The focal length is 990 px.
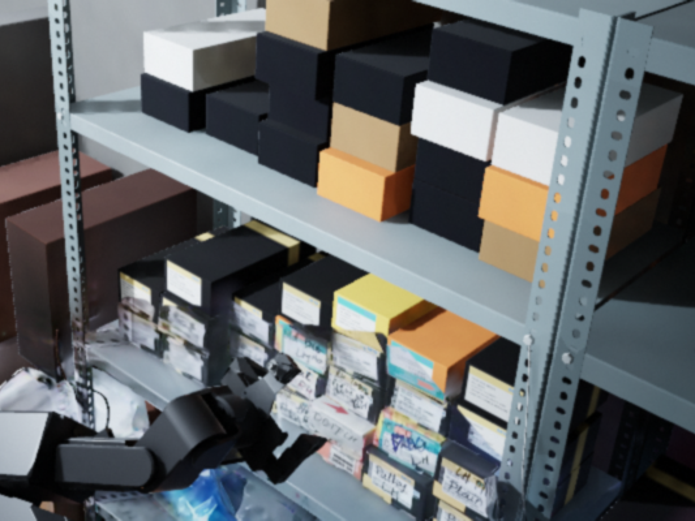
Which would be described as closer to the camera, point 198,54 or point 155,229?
point 198,54

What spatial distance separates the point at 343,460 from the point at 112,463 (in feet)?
1.75

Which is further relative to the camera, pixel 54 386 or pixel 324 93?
pixel 54 386

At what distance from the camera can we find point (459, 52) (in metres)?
1.18

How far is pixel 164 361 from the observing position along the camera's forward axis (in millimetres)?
1766

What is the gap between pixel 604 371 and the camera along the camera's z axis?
3.483 ft

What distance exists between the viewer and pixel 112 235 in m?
1.88

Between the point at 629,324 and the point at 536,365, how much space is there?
119 mm

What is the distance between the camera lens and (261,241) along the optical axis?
1748 mm

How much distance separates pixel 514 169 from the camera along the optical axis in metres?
1.16

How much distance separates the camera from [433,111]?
120.8 cm

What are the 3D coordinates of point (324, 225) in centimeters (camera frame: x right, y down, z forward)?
(-3.1, -4.5, 129.3)

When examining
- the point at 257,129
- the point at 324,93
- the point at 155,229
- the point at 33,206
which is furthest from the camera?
the point at 33,206

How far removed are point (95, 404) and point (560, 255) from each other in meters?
1.27

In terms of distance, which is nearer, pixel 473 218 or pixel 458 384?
pixel 473 218

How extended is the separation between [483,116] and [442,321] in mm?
399

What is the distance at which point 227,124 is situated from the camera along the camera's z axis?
149.7 cm

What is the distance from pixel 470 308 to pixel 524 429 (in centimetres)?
15.8

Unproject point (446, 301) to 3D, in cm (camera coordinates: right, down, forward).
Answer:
(11.9, 4.9, 117.8)

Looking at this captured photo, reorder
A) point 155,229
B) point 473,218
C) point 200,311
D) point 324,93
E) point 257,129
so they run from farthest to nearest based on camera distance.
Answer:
point 155,229, point 200,311, point 257,129, point 324,93, point 473,218

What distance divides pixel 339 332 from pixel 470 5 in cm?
62.6

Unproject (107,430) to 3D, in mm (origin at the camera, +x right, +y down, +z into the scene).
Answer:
(-278, 198, 1147)

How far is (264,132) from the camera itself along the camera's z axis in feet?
4.67
